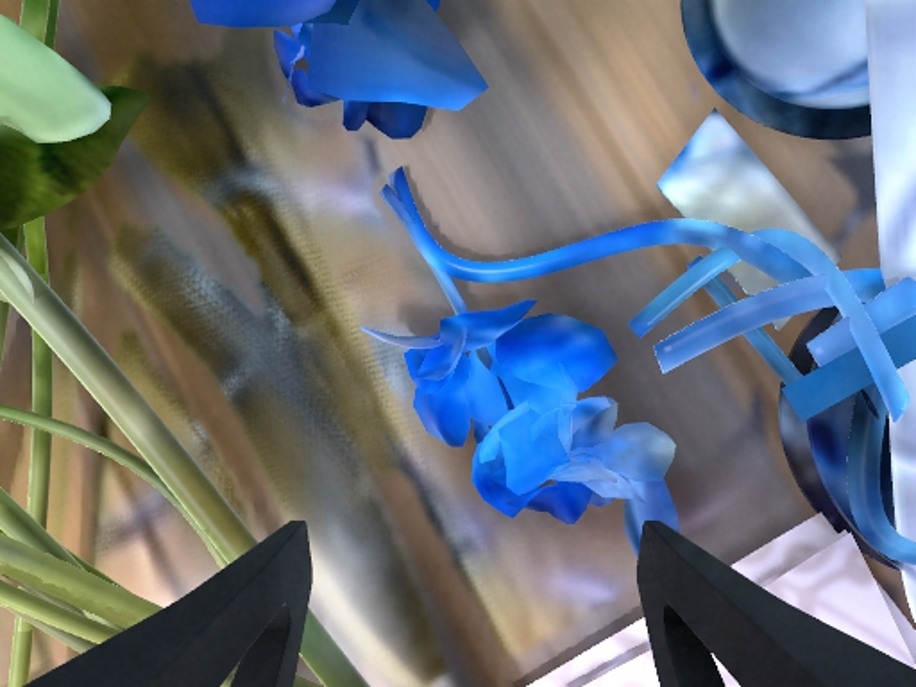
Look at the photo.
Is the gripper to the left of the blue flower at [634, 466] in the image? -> Yes
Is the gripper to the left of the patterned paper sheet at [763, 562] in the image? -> Yes
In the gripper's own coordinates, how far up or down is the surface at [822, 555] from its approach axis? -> 2.9cm down
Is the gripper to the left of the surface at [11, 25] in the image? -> No
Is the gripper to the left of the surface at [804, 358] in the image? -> Yes
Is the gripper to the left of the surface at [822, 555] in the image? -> Yes
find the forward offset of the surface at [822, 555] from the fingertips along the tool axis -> 3.0cm
